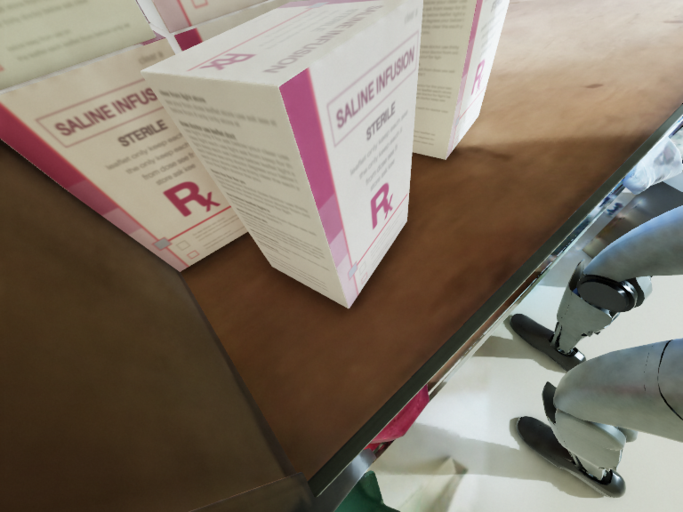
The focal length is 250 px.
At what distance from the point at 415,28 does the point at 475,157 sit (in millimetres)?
140

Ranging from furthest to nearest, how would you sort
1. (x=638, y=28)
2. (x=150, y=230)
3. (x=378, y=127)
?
(x=638, y=28) → (x=150, y=230) → (x=378, y=127)

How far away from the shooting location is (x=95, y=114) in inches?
4.28

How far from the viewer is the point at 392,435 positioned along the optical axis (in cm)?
37.2

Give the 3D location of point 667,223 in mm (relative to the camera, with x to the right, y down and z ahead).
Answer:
(479, -48, 370)

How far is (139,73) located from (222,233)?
95 mm

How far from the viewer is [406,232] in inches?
6.62

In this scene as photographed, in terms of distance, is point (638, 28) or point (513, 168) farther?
point (638, 28)

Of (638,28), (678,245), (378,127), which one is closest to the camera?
(378,127)

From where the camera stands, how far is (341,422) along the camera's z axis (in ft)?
0.364

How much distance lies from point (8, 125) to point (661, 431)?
580 millimetres

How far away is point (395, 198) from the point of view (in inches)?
5.37

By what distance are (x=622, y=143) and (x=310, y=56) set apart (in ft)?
0.823

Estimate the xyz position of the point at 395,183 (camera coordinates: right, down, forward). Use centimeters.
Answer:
(2.7, -3.7, 12.8)

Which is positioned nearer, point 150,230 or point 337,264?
point 337,264

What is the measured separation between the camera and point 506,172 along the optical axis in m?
0.187

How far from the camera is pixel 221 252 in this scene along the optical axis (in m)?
0.184

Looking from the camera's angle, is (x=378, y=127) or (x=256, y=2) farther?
(x=256, y=2)

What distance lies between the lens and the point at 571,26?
0.327 m

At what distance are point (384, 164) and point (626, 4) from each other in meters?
0.526

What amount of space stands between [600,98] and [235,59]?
1.028 feet

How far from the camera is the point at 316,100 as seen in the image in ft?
0.205

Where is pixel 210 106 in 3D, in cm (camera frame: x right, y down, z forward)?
(-3.7, -4.3, 7.2)
